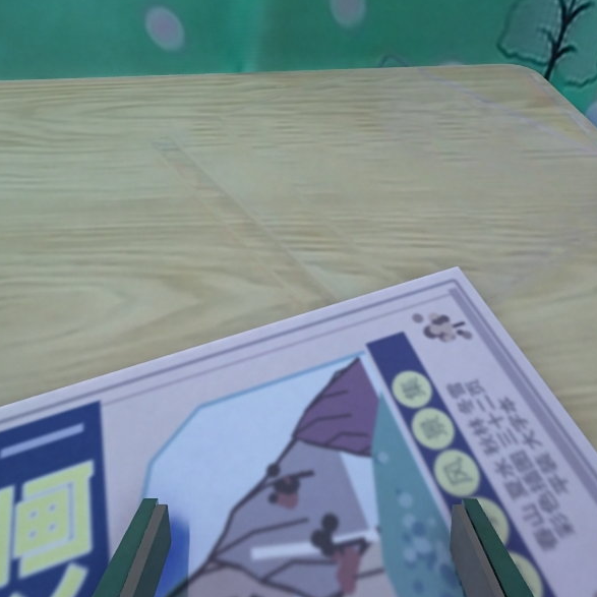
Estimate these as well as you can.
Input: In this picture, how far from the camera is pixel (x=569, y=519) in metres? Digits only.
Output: 0.140
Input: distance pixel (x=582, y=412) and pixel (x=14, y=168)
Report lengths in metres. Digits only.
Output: 0.311
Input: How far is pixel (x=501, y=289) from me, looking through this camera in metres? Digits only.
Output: 0.204
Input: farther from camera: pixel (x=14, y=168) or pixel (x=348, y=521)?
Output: pixel (x=14, y=168)
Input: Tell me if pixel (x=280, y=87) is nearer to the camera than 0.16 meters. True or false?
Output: False
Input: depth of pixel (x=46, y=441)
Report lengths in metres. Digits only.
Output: 0.156
